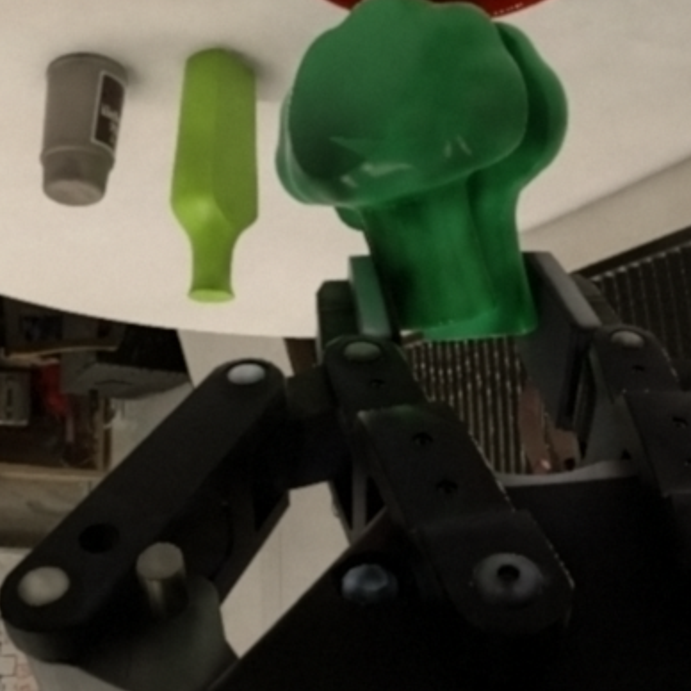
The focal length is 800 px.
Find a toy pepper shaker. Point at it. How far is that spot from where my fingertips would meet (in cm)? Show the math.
Where the fingertips would meet: at (443, 297), depth ≈ 17.0 cm
Toy pepper shaker: at (86, 162), depth ≈ 36.2 cm
Forward = object depth − fingertip depth = 36.2 − 17.0 = 19.2 cm
Right of the fingertips ≈ -13.2 cm
Down from the fingertips ≈ -6.0 cm
Distance = √(forward² + right² + down²) = √(19.2² + (-13.2)² + (-6.0)²) = 24.1 cm
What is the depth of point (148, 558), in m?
0.083
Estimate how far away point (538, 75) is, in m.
0.133
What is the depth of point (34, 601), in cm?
7.6
